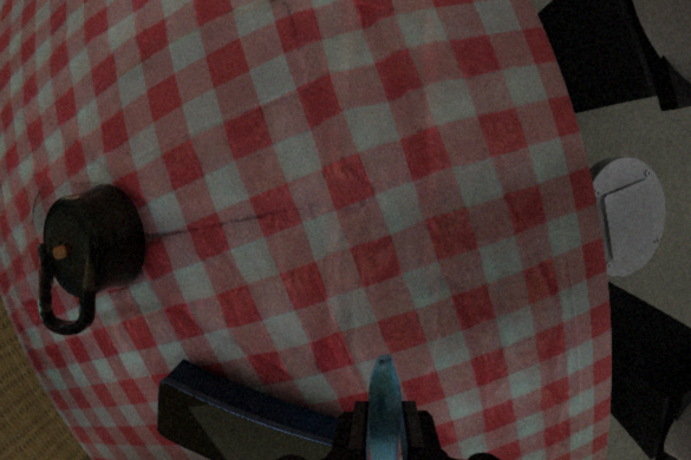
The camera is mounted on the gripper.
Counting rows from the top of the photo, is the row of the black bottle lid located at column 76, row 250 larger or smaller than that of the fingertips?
smaller
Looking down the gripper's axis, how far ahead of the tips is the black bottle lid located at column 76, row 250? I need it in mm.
60 mm
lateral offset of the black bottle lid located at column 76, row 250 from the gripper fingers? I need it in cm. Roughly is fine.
24 cm left
